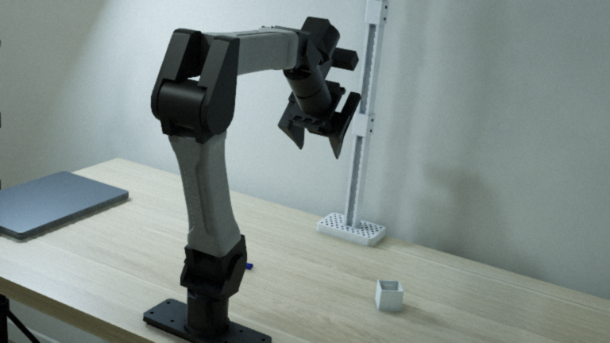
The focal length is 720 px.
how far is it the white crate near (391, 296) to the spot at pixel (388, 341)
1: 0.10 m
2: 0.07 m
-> 1
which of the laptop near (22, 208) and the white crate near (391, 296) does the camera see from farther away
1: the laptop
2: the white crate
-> 1
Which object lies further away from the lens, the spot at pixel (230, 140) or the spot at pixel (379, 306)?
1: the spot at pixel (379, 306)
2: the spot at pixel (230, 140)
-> 2
